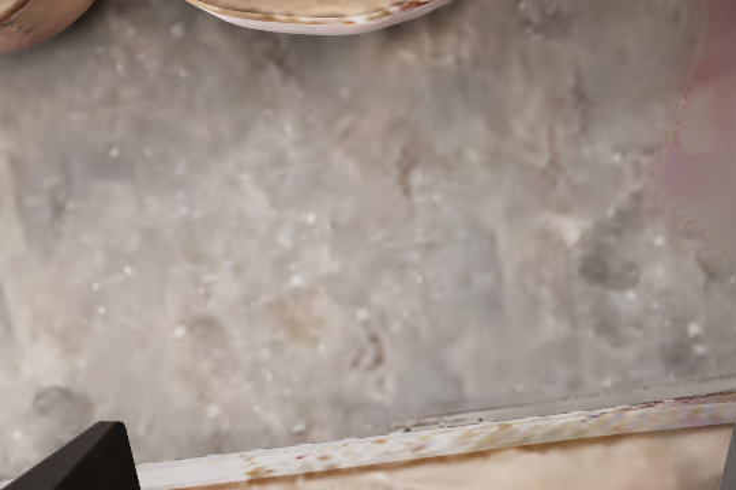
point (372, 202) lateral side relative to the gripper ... left
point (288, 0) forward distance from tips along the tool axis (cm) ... 7
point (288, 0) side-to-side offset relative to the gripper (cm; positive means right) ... -2
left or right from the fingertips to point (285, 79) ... left
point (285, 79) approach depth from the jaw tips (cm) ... 9
